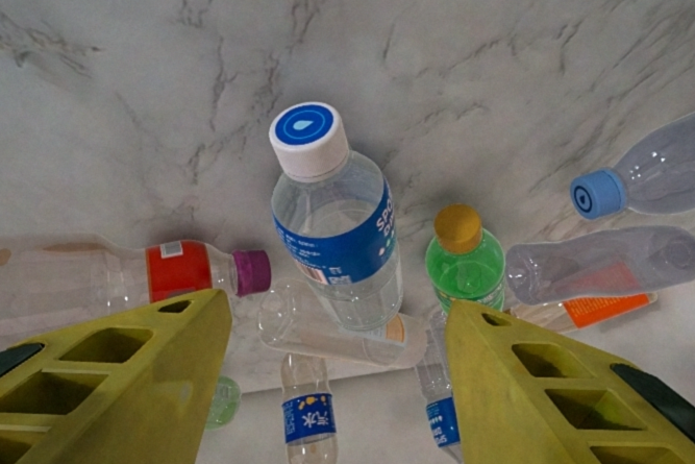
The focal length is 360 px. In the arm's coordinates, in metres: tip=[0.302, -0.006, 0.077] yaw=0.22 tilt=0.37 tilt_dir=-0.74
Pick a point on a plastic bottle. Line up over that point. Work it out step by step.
Plastic bottle: at (693, 171)
Going straight down, the gripper lands at: (293, 68)
Gap right in the picture ≈ 0.220 m
Gap up in the picture ≈ -0.050 m
Picture right, in the arm's axes = (cos(yaw), sin(yaw)) = (cos(0.22), sin(0.22)) = (0.976, 0.218)
Picture up, in the arm's axes = (-sin(yaw), cos(yaw)) = (-0.218, 0.976)
Move = gap right * picture right + gap up * picture up = 0.220 * (0.976, 0.218) + (-0.050) * (-0.218, 0.976) = (0.226, -0.001) m
New position = tip + move = (0.302, -0.006) + (0.226, -0.001) = (0.528, -0.007) m
Distance to move = sqrt(0.226^2 + (-0.001)^2) = 0.226 m
Lined up to begin with (within 0.02 m)? 0.226 >= 0.02, so no
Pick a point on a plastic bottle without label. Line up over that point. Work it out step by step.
Plastic bottle without label: at (535, 284)
Going straight down, the gripper lands at: (293, 68)
Gap right in the picture ≈ 0.180 m
Gap up in the picture ≈ -0.176 m
Picture right, in the arm's axes = (cos(yaw), sin(yaw)) = (cos(0.22), sin(0.22)) = (0.976, 0.218)
Picture up, in the arm's axes = (-sin(yaw), cos(yaw)) = (-0.218, 0.976)
Move = gap right * picture right + gap up * picture up = 0.180 * (0.976, 0.218) + (-0.176) * (-0.218, 0.976) = (0.214, -0.133) m
New position = tip + move = (0.302, -0.006) + (0.214, -0.133) = (0.516, -0.139) m
Distance to move = sqrt(0.214^2 + (-0.133)^2) = 0.252 m
Lined up to begin with (within 0.02 m)? 0.252 >= 0.02, so no
